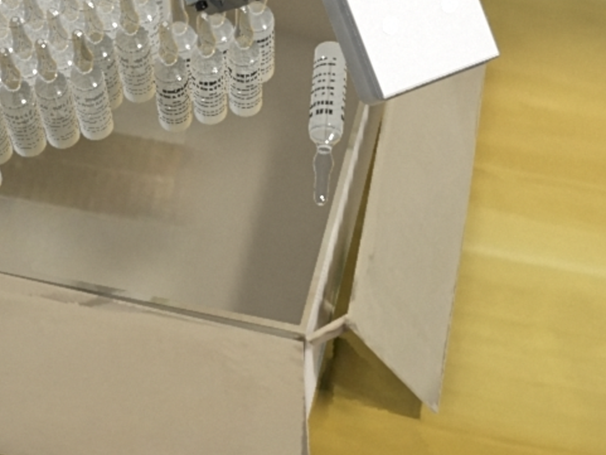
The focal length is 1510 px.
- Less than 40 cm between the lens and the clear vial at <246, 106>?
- no
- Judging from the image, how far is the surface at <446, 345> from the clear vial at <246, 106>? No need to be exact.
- 17 cm
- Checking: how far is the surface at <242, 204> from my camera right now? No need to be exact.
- 78 cm
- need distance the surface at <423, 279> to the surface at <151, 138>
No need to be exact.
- 18 cm
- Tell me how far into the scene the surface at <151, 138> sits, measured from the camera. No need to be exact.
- 80 cm
